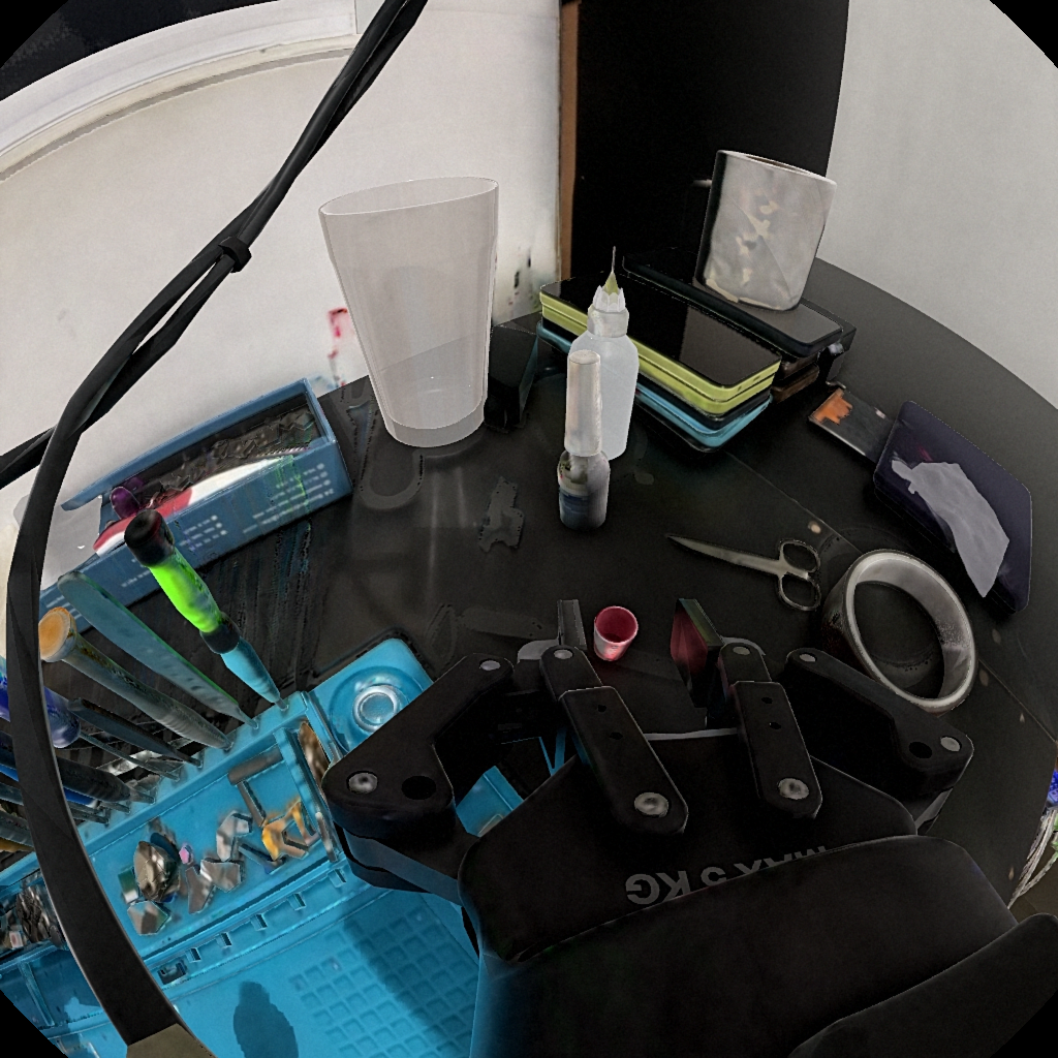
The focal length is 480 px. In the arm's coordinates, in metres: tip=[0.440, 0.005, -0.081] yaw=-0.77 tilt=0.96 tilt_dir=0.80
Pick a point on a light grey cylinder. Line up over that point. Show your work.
Light grey cylinder: at (741, 227)
Spot straight below the gripper: (618, 643)
Error right in the picture ≈ 0.091 m
Error up in the picture ≈ 0.223 m
Picture right, in the arm's axes = (cos(yaw), sin(yaw)) = (cos(-0.77), sin(-0.77)) = (0.718, -0.696)
Picture up, in the arm's axes = (-sin(yaw), cos(yaw)) = (0.696, 0.718)
Move = error right × picture right + error up × picture up = 0.091 × (0.718, -0.696) + 0.223 × (0.696, 0.718) = (0.221, 0.097) m
New position = tip + move = (0.440, 0.005) + (0.221, 0.097) = (0.661, 0.102) m
Length of the move = √(0.221² + 0.097²) = 0.241 m
Lined up before the move (within 0.02 m)? 0.241 ≥ 0.02, so no
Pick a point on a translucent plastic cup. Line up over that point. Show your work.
Translucent plastic cup: at (436, 331)
Spot straight below the gripper: (618, 643)
Error right in the picture ≈ -0.082 m
Error up in the picture ≈ 0.122 m
Picture right, in the arm's axes = (cos(yaw), sin(yaw)) = (cos(-0.77), sin(-0.77)) = (0.718, -0.696)
Picture up, in the arm's axes = (-sin(yaw), cos(yaw)) = (0.696, 0.718)
Move = error right × picture right + error up × picture up = -0.082 × (0.718, -0.696) + 0.122 × (0.696, 0.718) = (0.026, 0.145) m
New position = tip + move = (0.440, 0.005) + (0.026, 0.145) = (0.466, 0.150) m
Length of the move = √(0.026² + 0.145²) = 0.147 m
Lined up before the move (within 0.02 m)? 0.147 ≥ 0.02, so no
